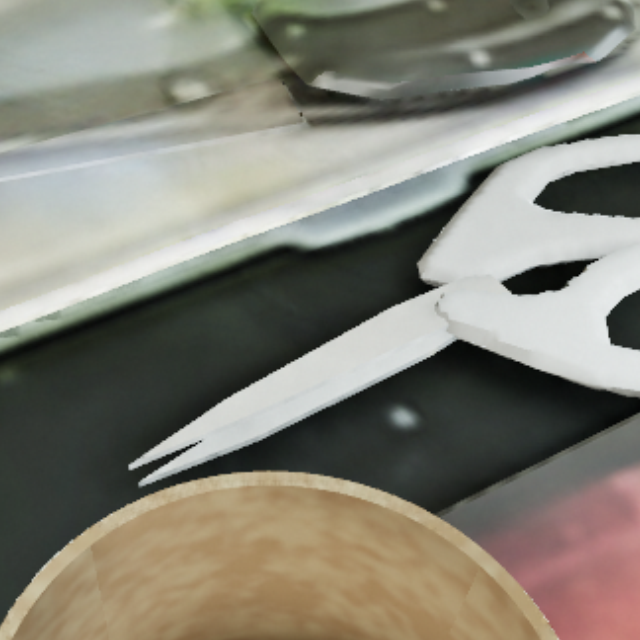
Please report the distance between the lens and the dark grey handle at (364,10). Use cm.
Depth: 41.4 cm.

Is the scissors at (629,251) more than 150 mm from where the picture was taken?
yep

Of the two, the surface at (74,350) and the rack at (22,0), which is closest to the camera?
It's the surface at (74,350).

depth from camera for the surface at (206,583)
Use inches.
Close to 7.8 in.

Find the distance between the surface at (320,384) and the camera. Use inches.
It's 12.7 in away.

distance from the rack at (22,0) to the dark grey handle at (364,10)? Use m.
About 0.107 m, straight-line.

